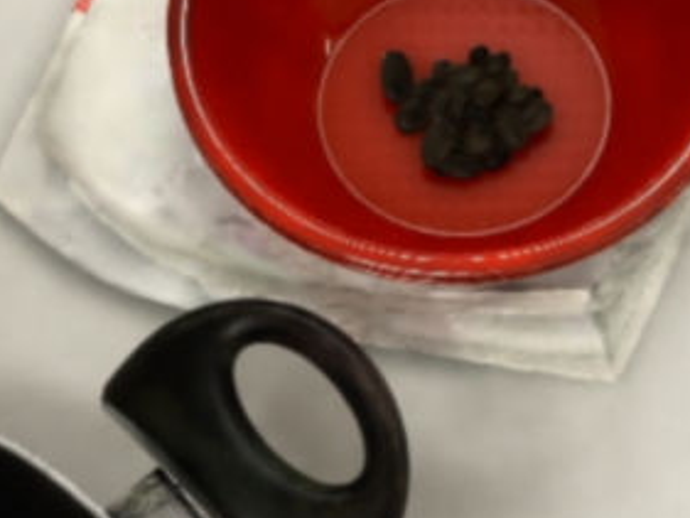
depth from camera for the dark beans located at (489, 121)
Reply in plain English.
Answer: Its depth is about 69.5 cm.
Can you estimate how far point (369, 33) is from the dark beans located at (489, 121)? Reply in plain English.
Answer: That's roughly 4.9 cm.
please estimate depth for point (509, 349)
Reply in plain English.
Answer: About 67.4 cm from the camera.
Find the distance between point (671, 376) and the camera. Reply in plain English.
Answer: The depth is 67.3 cm.
